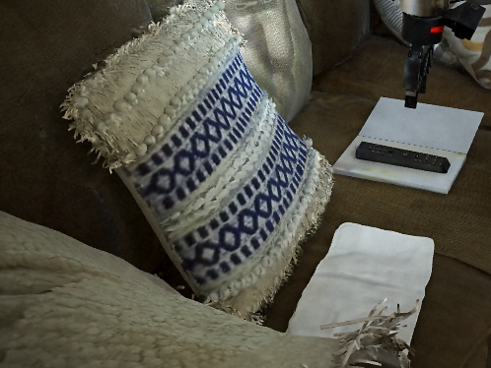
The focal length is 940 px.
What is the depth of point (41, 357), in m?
0.823
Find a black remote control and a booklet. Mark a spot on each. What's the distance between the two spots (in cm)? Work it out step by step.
Black remote control: at (371, 151), depth ≈ 180.7 cm
Booklet: at (443, 133), depth ≈ 190.7 cm
Offset in the image plane ≈ 15.3 cm
Depth offset = 190.7 − 180.7 = 10.0 cm
Distance = √(offset in the image plane² + depth offset²) = √(15.3² + 10.0²) = 18.3 cm
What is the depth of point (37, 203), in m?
1.226
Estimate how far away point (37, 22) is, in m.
1.326
